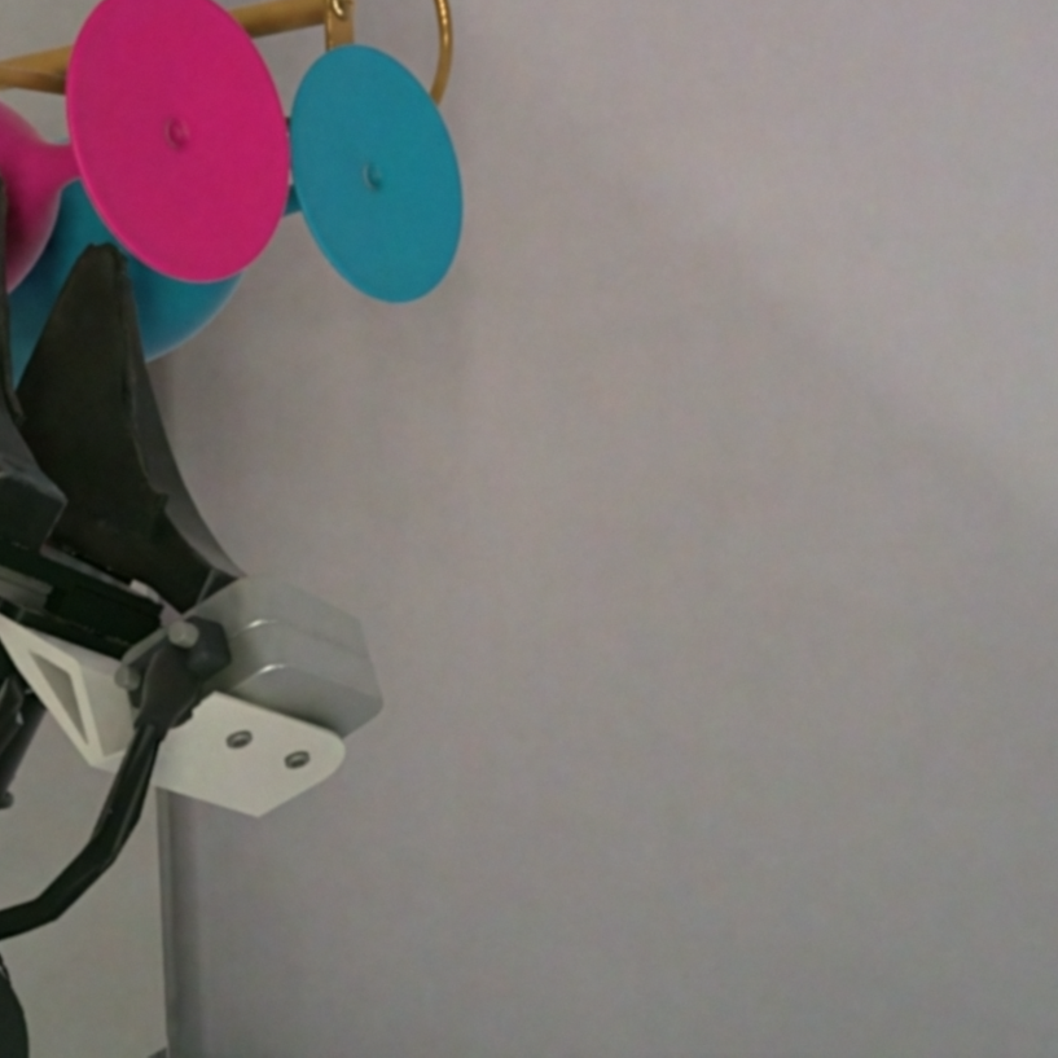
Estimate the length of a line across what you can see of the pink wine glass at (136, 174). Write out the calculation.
Real size ~ 6.4 cm
Edges: (86, 18), (169, 275)
Size in the image = sqrt((169 - 86)**2 + (275 - 18)**2) = 270 px
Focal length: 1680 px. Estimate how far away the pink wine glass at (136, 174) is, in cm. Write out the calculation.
Distance from the camera = focal length * real size / size in the image = 1680 * 6.4 / 270 = 39.8 cm
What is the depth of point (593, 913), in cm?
79.4
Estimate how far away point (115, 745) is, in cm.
34.4
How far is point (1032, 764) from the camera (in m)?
0.669
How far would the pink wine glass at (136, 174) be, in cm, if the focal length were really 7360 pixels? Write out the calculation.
Distance from the camera = focal length * real size / size in the image = 7360 * 6.4 / 270 = 174.5 cm
